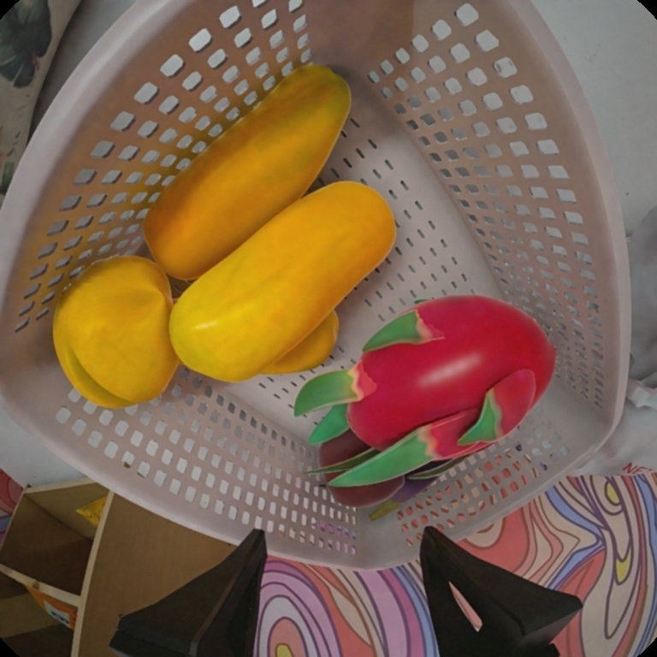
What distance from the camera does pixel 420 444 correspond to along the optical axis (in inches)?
4.98

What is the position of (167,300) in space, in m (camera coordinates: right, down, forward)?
(-0.064, -0.011, 0.112)

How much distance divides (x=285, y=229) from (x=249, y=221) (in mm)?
22

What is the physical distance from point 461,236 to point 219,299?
0.504 feet

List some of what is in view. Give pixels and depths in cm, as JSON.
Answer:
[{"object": "red dragon fruit", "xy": [487, 351], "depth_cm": 12.5}, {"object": "yellow rounded fruit", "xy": [119, 369], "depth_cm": 9.9}, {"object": "yellow elongated food", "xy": [224, 334], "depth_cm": 10.1}, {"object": "plastic basket", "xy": [586, 424], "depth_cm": 18.2}]

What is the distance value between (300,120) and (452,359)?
0.117 m

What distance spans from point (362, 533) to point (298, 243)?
10.16 inches

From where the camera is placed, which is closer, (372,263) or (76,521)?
(372,263)

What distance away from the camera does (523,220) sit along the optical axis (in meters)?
0.120

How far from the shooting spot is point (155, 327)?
4.10 inches

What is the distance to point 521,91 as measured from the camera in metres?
0.133

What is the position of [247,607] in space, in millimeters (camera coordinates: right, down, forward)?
(-31, 107, 82)

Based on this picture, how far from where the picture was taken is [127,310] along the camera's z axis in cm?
10.0

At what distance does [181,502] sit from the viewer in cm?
14.3

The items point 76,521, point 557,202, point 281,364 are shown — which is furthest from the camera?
point 76,521

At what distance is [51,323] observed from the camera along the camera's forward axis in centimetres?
11.3

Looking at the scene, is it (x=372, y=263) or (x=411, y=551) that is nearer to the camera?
(x=372, y=263)

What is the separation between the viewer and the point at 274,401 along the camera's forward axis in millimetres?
233
